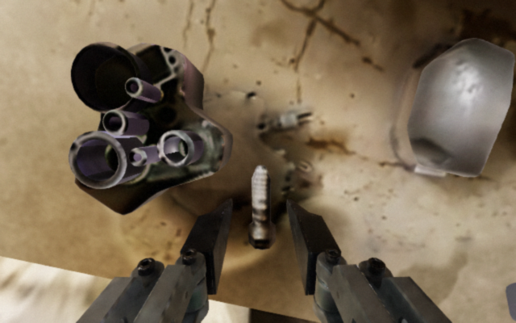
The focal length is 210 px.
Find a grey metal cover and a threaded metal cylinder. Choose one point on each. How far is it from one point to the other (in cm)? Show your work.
Grey metal cover: at (476, 114), depth ≈ 11.4 cm
Threaded metal cylinder: at (260, 229), depth ≈ 13.3 cm
Offset across the image ≈ 13.5 cm
Depth offset = 13.3 - 11.4 = 1.9 cm
Total distance = √(offset across the image² + depth offset²) = √(13.5² + 1.9²) = 13.6 cm
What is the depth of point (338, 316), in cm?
7.1
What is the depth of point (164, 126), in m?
0.118
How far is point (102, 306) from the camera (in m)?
0.049
